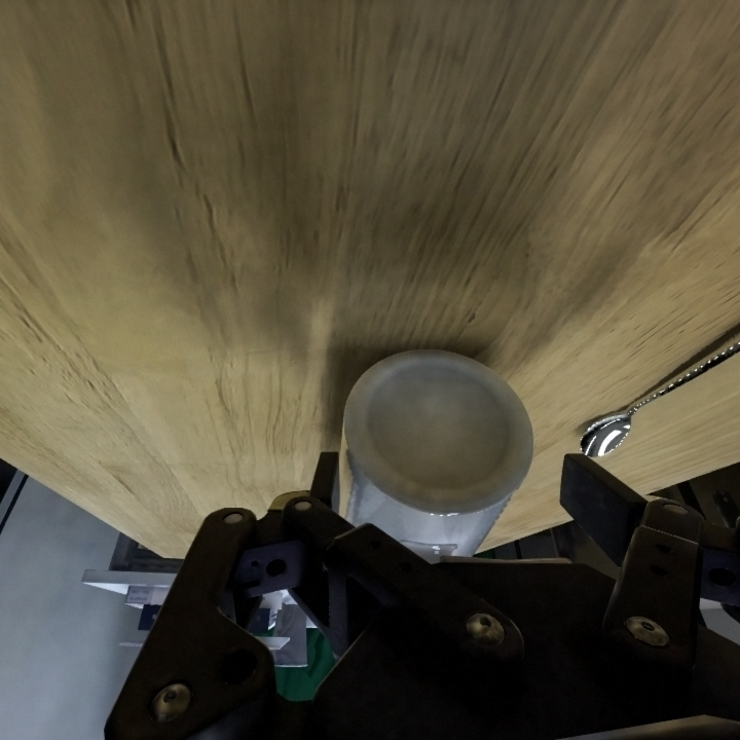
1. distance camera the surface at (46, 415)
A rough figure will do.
23 centimeters
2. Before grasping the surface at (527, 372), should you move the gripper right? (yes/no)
yes
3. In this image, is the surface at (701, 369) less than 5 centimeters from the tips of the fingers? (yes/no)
no
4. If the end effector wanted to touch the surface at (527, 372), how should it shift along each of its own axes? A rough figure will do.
right 4 centimeters, up 3 centimeters and forward 2 centimeters
